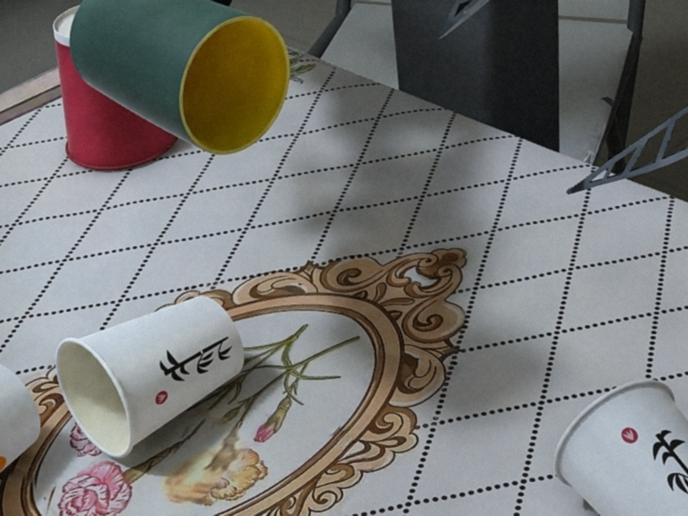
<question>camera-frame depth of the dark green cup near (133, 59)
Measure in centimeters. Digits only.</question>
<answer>66.6</answer>
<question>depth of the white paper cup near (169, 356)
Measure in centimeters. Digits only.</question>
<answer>75.1</answer>
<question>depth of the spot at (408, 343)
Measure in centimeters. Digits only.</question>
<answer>82.4</answer>
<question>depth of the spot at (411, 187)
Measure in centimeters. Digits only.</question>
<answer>96.4</answer>
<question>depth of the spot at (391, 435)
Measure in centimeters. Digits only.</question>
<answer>75.9</answer>
